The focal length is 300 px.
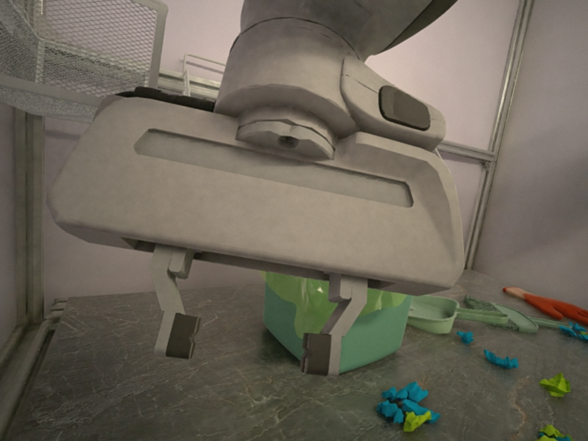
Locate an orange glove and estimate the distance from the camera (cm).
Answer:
(549,306), 70.9 cm

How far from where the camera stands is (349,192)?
0.525ft

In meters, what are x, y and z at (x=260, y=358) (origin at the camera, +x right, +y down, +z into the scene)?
(-0.044, 0.182, 0.402)

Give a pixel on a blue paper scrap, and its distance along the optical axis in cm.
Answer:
[506, 363], 44.2 cm

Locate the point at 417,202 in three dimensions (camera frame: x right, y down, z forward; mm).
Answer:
(66, -9, 162)

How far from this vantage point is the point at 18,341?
45.1 cm

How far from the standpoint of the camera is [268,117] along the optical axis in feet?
0.494

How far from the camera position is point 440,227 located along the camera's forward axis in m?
0.158

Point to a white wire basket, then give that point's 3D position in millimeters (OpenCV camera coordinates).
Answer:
(186, 75), at (-160, -217, 454)

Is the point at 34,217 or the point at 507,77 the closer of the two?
the point at 34,217

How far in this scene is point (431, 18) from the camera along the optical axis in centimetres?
17.0

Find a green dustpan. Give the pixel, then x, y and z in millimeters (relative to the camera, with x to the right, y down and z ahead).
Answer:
[433, 316], at (277, 190, 602)

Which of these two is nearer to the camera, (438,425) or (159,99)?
(159,99)

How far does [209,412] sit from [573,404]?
1.479 feet

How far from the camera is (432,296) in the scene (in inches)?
25.38

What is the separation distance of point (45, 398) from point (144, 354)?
0.335ft

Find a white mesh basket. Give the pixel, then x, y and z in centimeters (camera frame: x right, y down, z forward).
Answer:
(16, 94), at (-25.1, -11.4, 27.5)

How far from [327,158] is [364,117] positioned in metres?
0.027

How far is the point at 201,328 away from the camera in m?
0.455

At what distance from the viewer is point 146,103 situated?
154 millimetres

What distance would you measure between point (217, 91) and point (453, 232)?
51.6cm

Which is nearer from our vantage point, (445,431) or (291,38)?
(291,38)
